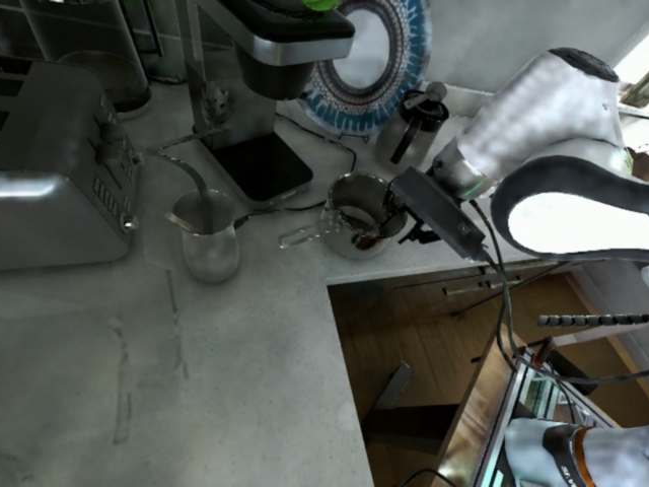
How far into the scene is the grey container at column 209, row 264, counting from the camera?
A. 431 millimeters B. 1817 millimeters C. 885 millimeters D. 3733 millimeters
A. 431 millimeters
Say how far point column 91, row 453 is from the steel pot at column 344, row 196.
A. 583 millimeters B. 2301 millimeters C. 1158 millimeters
A. 583 millimeters
Give me the depth of the steel pot at column 344, row 196.
A. 645 millimeters B. 1191 millimeters C. 4066 millimeters D. 2201 millimeters
A. 645 millimeters
